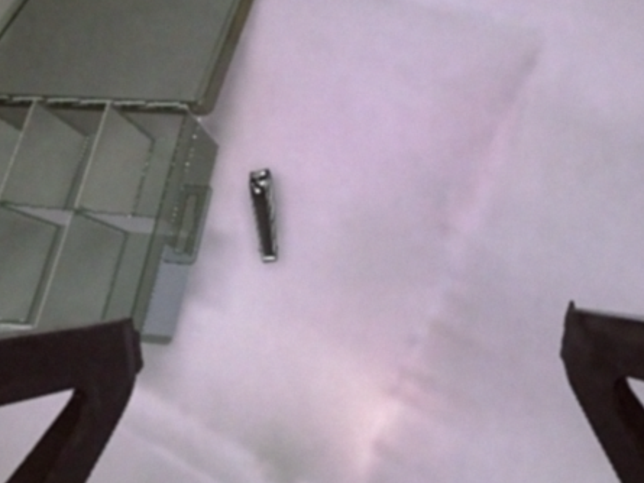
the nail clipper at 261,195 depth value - 248 millimeters
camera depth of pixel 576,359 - 85 millimeters
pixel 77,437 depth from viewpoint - 79 millimeters
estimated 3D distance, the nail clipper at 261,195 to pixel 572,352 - 189 millimeters
